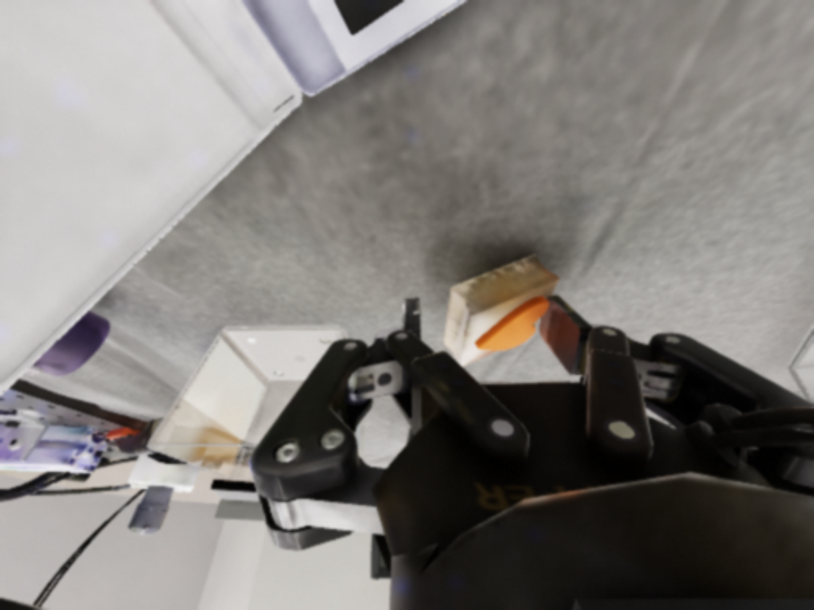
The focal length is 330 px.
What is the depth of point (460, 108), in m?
0.109
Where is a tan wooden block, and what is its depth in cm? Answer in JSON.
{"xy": [507, 299], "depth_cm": 14.3}
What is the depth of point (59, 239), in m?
0.080
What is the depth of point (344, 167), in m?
0.126
